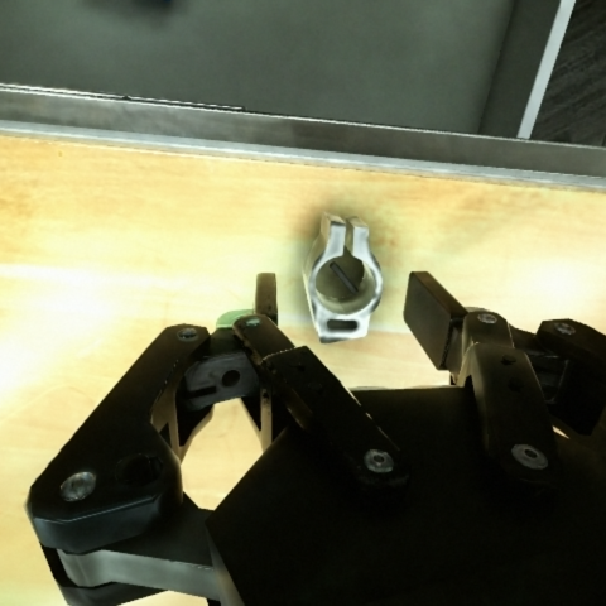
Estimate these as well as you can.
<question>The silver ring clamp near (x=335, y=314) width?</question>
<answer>3.1 cm</answer>
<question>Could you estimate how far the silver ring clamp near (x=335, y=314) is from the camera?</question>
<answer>17.1 cm</answer>
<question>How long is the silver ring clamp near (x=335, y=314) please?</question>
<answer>5.5 cm</answer>
